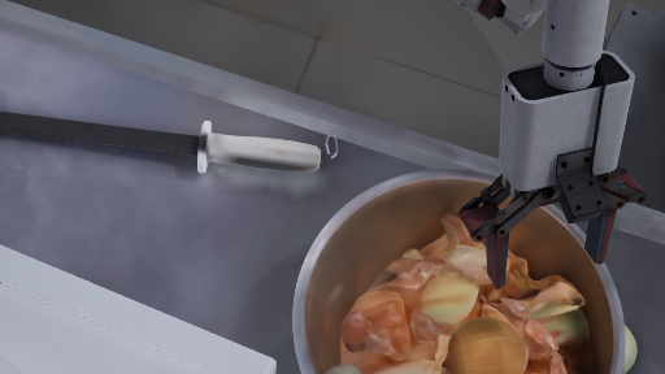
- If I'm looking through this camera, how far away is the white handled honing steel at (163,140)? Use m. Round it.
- 1.13 m
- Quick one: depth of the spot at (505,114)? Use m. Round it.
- 0.73 m
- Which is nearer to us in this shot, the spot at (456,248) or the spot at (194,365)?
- The spot at (194,365)
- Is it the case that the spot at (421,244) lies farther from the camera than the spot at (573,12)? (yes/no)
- Yes
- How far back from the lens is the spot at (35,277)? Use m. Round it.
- 0.81 m
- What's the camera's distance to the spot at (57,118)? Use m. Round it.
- 1.15 m
